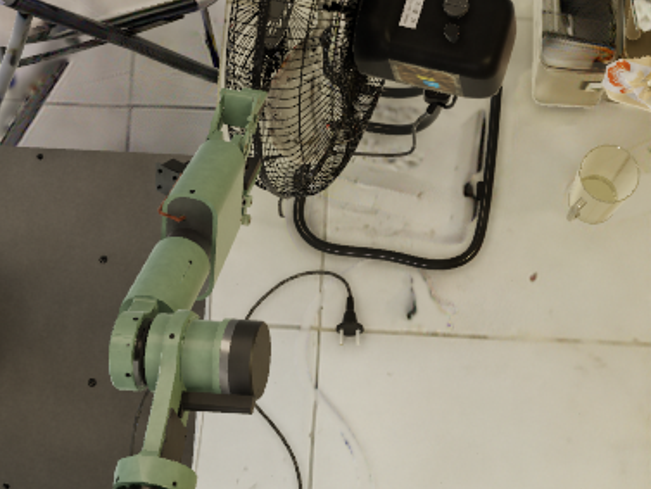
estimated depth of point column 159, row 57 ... 2.5 m
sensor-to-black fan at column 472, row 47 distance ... 1.5 m
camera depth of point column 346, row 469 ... 1.8 m
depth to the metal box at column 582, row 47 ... 1.7 m
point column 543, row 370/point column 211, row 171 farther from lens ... Point column 543, row 370
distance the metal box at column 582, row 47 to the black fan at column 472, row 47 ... 0.2 m
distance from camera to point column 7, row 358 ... 2.3 m
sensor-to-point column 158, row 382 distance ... 1.1 m
